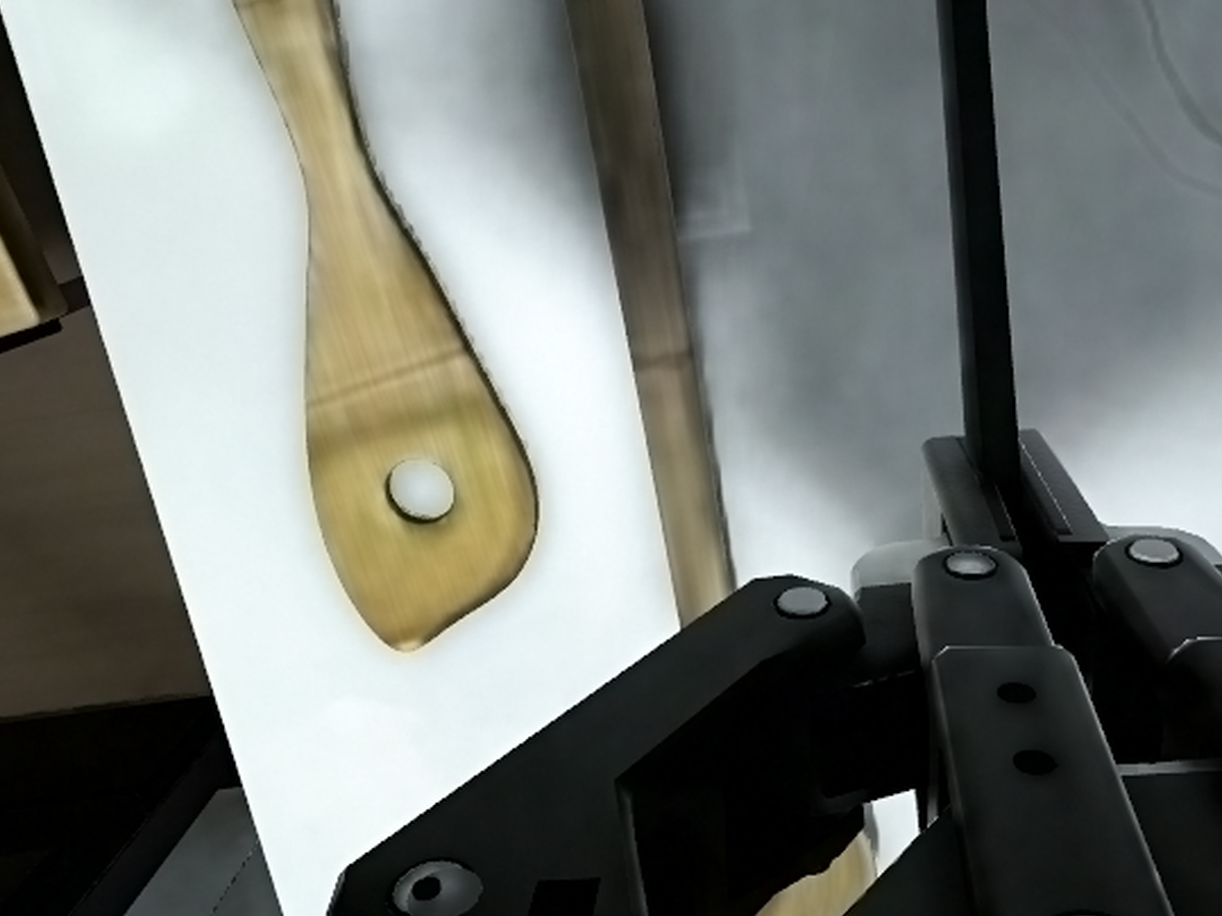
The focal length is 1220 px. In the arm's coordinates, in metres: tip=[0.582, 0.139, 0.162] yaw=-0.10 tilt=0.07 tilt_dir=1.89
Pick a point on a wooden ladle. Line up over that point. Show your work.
Wooden ladle: at (676, 418)
Where the gripper would land: (883, 287)
Offset right in the picture ≈ -0.055 m
Offset up in the picture ≈ -0.029 m
Picture right, in the arm's axes = (cos(yaw), sin(yaw)) = (cos(-0.10), sin(-0.10)) = (0.995, -0.100)
Picture up, in the arm's axes = (-sin(yaw), cos(yaw)) = (0.100, 0.995)
Move = offset right × picture right + offset up × picture up = -0.055 × (0.995, -0.100) + (-0.029) × (0.100, 0.995) = (-0.058, -0.023) m
New position = tip + move = (0.582, 0.139) + (-0.058, -0.023) = (0.524, 0.116) m
Distance to move = √((-0.058)² + (-0.023)²) = 0.062 m
Lined up before moving (within 0.02 m)? 0.062 ≥ 0.02, so no
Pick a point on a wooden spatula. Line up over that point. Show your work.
Wooden spatula: at (391, 323)
Where the gripper would land: (883, 287)
Offset right in the picture ≈ -0.129 m
Offset up in the picture ≈ -0.003 m
Picture right, in the arm's axes = (cos(yaw), sin(yaw)) = (cos(-0.10), sin(-0.10)) = (0.995, -0.100)
Picture up, in the arm's axes = (-sin(yaw), cos(yaw)) = (0.100, 0.995)
Move = offset right × picture right + offset up × picture up = -0.129 × (0.995, -0.100) + (-0.003) × (0.100, 0.995) = (-0.129, 0.010) m
New position = tip + move = (0.582, 0.139) + (-0.129, 0.010) = (0.453, 0.149) m
Distance to move = √((-0.129)² + 0.010²) = 0.129 m
Lined up before moving (within 0.02 m)? 0.129 ≥ 0.02, so no
